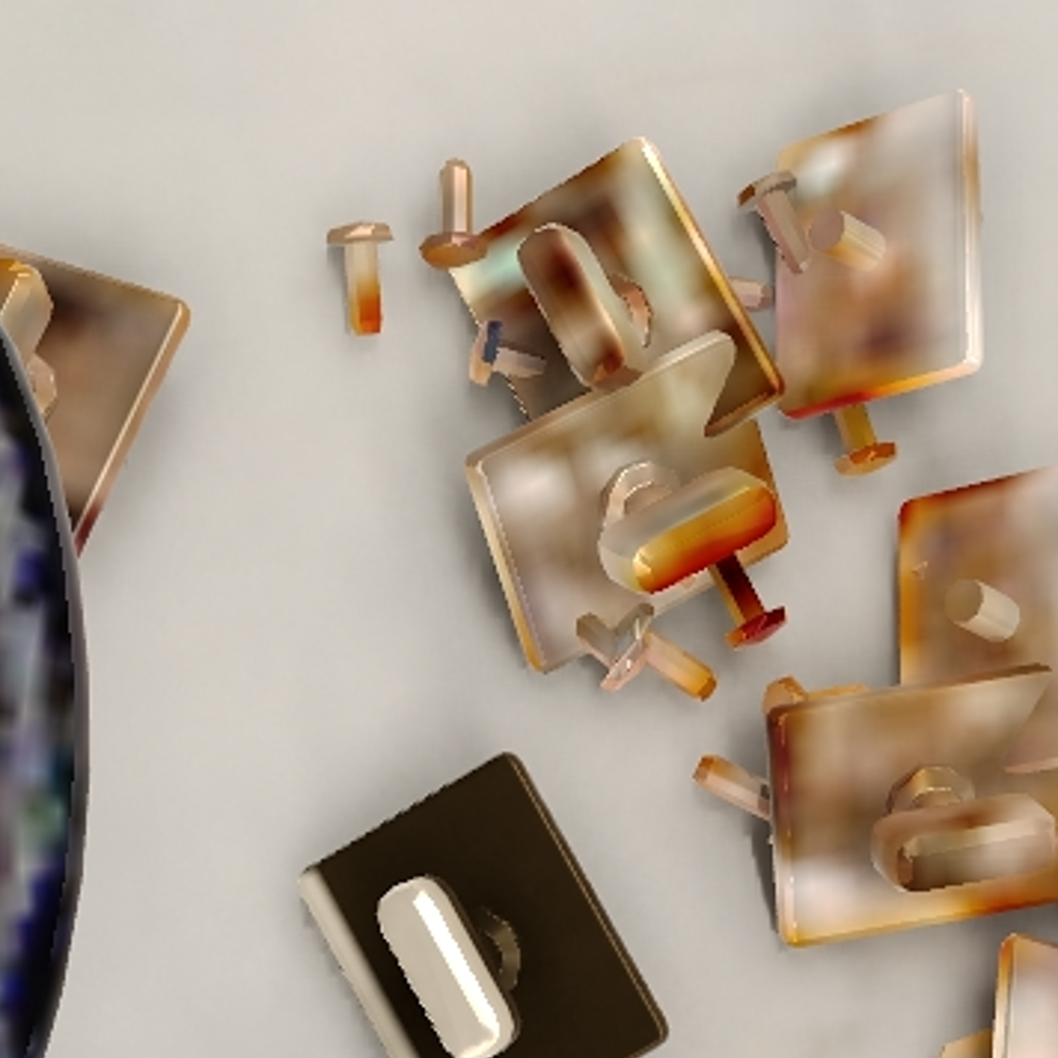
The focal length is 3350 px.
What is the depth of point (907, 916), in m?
0.265
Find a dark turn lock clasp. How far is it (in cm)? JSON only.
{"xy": [488, 940], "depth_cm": 24.9}
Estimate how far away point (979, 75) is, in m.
0.298
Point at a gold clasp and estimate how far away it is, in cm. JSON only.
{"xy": [581, 494], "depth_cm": 26.4}
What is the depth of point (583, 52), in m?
0.289
